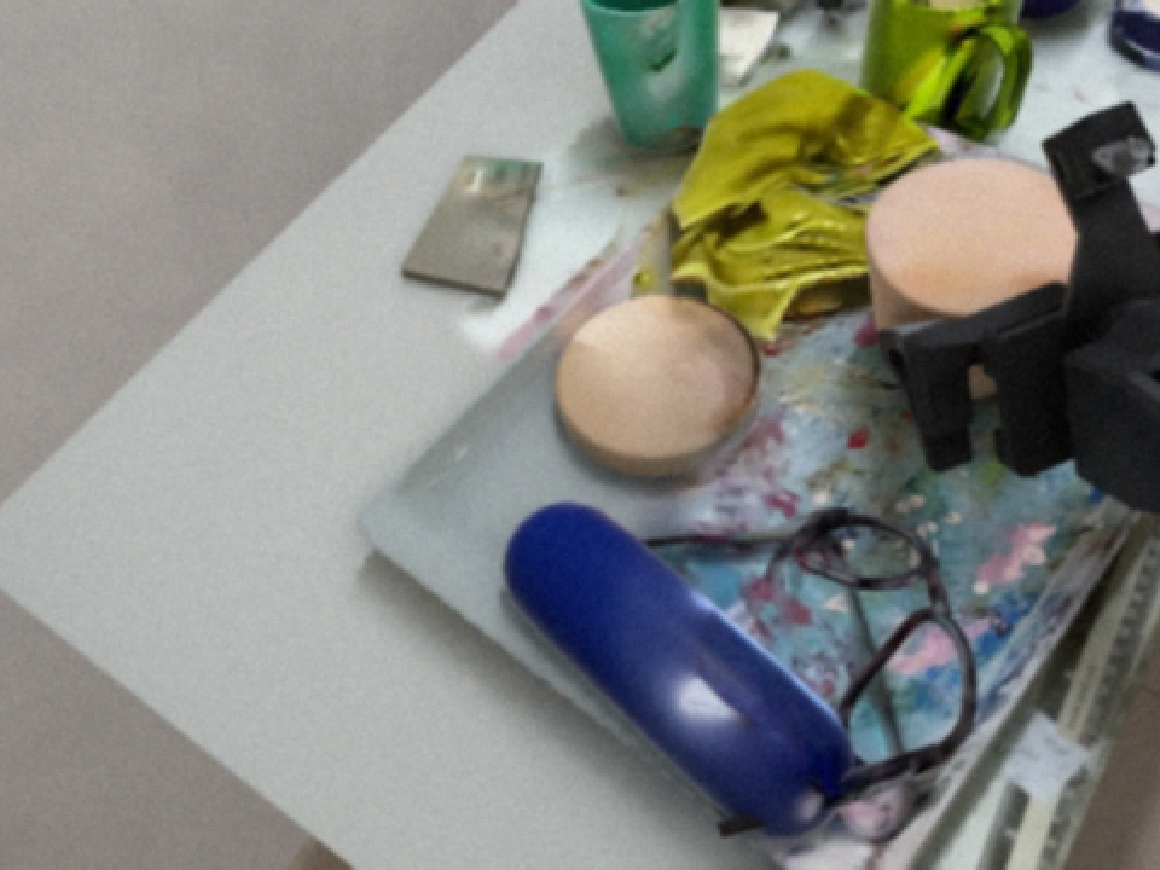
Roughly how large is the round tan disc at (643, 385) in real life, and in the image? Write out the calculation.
Real size ≈ 10.8 cm
Opposite edges: (556, 385), (763, 385)
Apparent size = 763 - 556 = 207 px
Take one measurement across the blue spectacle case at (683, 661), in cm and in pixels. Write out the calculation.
Real size ≈ 6.0 cm
Opposite edges: (628, 721), (727, 614)
Apparent size = √((727 - 628)² + (721 - 614)²) = 146 px
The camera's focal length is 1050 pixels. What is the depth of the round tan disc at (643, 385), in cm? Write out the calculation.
Distance = focal length · real size / apparent size = 1050 · 10.8 / 207 = 54.8 cm
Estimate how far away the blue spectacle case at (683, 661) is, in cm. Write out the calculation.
Distance = focal length · real size / apparent size = 1050 · 6.0 / 146 = 43.2 cm
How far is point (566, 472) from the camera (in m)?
0.55
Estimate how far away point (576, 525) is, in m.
0.46
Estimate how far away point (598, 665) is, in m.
0.44
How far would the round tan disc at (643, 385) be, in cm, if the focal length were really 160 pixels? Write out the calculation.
Distance = focal length · real size / apparent size = 160 · 10.8 / 207 = 8.3 cm
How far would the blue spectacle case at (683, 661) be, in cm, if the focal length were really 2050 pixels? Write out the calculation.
Distance = focal length · real size / apparent size = 2050 · 6.0 / 146 = 84.2 cm
